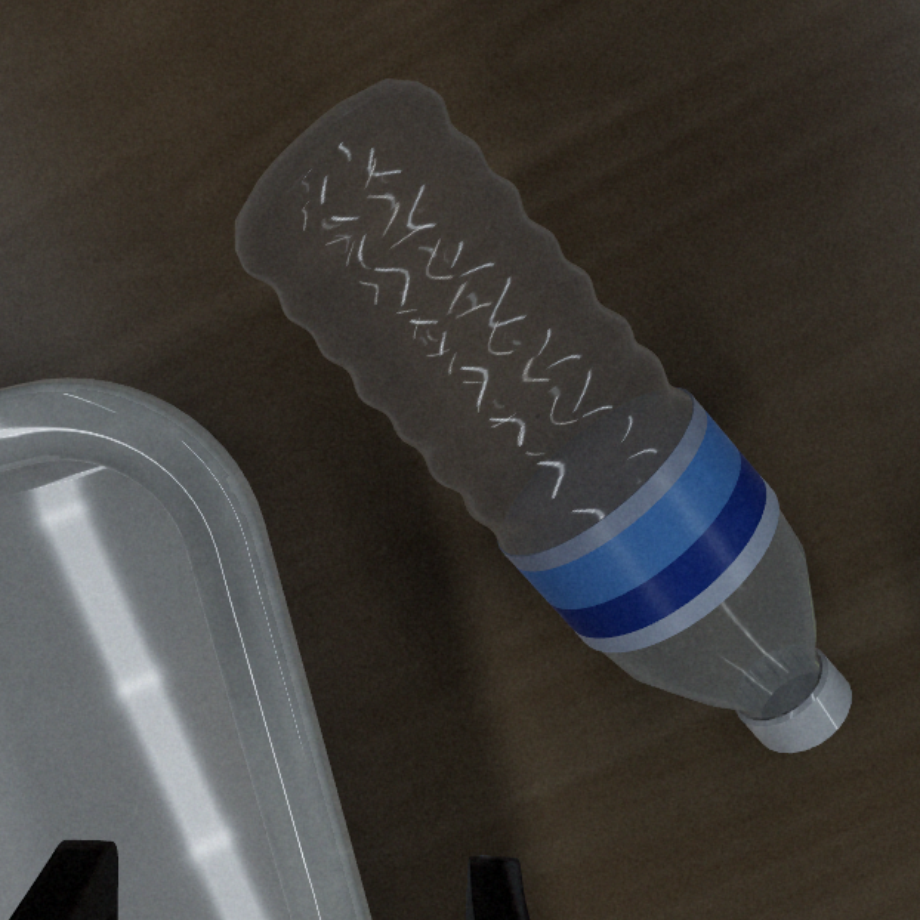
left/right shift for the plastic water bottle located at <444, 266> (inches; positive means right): +1
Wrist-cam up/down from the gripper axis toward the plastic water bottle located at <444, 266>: up
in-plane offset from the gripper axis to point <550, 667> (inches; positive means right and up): +2, -1
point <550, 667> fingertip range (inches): 6
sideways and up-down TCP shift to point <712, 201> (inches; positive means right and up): +4, +4
